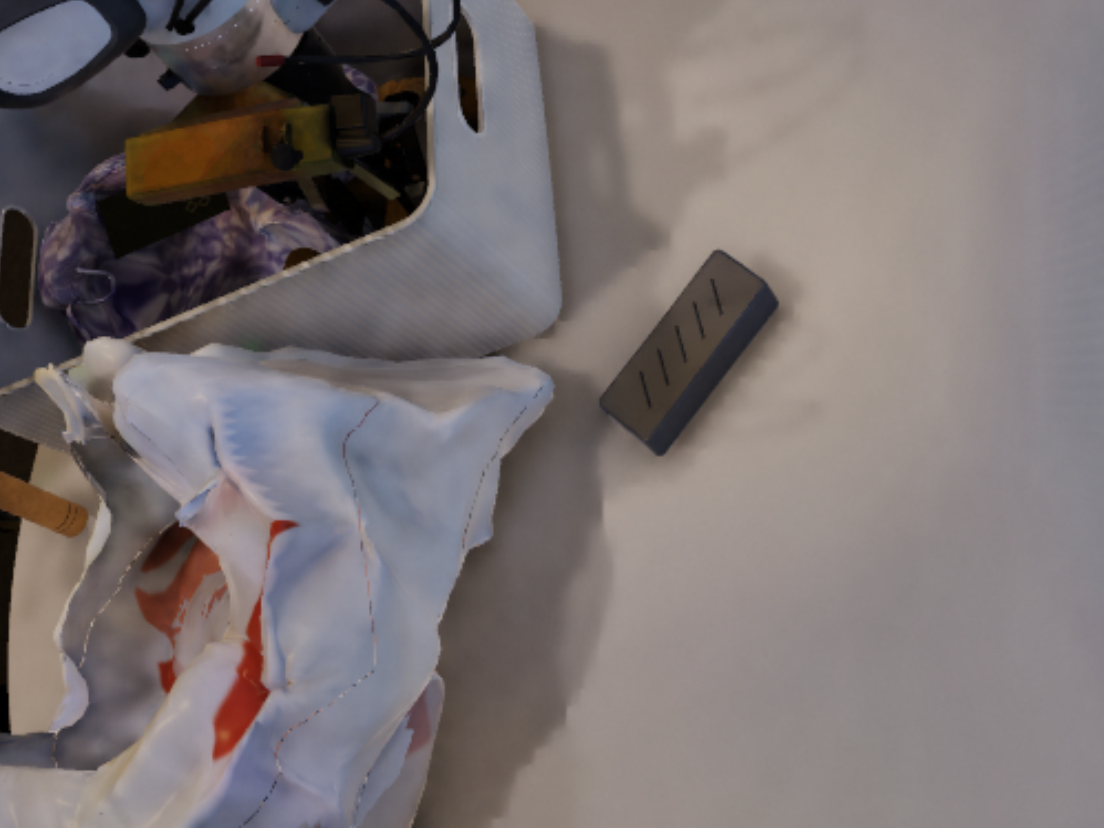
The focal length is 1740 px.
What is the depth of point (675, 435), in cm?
107.1
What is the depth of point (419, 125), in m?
1.088
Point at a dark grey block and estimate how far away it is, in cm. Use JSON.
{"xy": [700, 335], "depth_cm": 106.6}
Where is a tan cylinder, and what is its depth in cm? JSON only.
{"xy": [5, 499], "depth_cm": 120.2}
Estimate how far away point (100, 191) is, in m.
1.210
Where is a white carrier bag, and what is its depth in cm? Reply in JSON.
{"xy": [357, 463], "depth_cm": 99.5}
